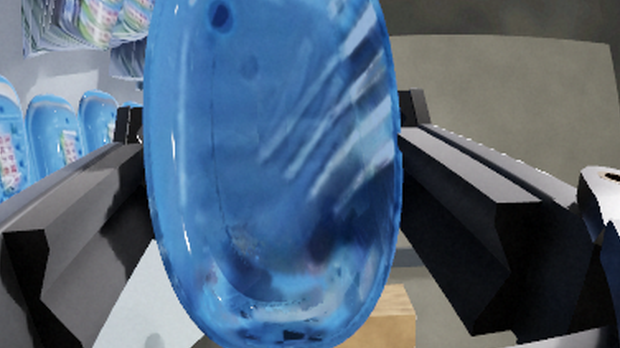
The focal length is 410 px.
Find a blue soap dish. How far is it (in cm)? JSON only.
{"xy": [277, 264], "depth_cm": 11.1}
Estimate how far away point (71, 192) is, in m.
0.06
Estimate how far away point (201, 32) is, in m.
0.10
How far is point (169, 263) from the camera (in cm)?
9.2
